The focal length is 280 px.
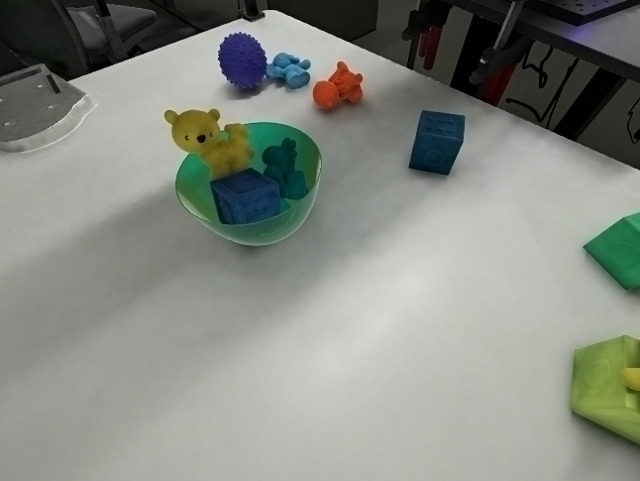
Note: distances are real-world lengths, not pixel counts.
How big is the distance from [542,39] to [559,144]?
5.61 inches

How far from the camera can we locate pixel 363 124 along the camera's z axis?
448mm

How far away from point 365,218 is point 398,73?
35.5 centimetres

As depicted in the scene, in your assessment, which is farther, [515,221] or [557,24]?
[557,24]

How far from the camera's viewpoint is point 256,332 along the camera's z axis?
276mm

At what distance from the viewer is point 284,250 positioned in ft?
1.070

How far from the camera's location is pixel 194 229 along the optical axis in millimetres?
351

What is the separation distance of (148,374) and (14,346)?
152 millimetres

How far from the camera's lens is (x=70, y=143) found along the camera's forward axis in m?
0.465

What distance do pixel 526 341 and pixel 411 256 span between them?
0.129 m

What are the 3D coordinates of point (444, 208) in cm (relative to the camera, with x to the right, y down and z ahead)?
(15.6, -4.0, 34.6)

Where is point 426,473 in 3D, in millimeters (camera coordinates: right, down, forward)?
(81, 177, 211)

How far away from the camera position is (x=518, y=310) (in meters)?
0.273

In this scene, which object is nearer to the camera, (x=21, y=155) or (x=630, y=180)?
(x=630, y=180)

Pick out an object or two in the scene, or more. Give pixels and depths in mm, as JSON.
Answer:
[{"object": "orange toy animal", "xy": [337, 85], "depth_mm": 456}, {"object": "yellow toy animal", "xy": [209, 148], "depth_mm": 289}, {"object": "dark blue cube", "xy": [440, 158], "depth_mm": 358}]

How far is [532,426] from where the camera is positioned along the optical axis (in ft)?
0.731

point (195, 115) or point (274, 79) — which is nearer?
point (195, 115)

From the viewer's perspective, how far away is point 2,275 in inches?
12.97
